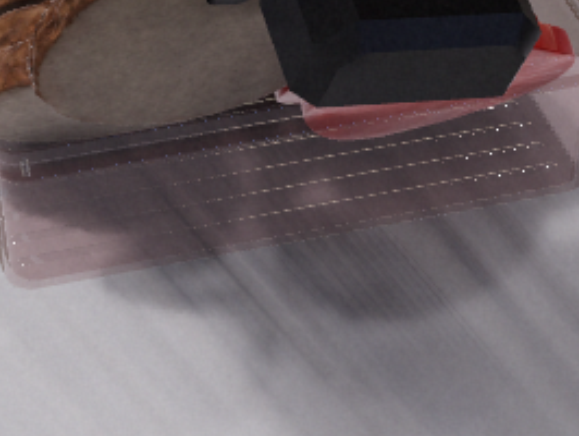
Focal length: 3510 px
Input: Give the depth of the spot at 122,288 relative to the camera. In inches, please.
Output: The distance between the lens and the spot at 122,288 is 40.3 inches.
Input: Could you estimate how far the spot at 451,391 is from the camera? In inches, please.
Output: Along the camera's viewing axis, the spot at 451,391 is 38.9 inches out.
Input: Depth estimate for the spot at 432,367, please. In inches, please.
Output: In this image, the depth of the spot at 432,367 is roughly 39.2 inches.
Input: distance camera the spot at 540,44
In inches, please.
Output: The spot at 540,44 appears at a camera distance of 40.1 inches.
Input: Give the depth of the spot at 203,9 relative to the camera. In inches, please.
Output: Along the camera's viewing axis, the spot at 203,9 is 37.6 inches out.
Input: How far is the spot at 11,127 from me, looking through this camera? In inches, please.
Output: The depth of the spot at 11,127 is 41.1 inches.
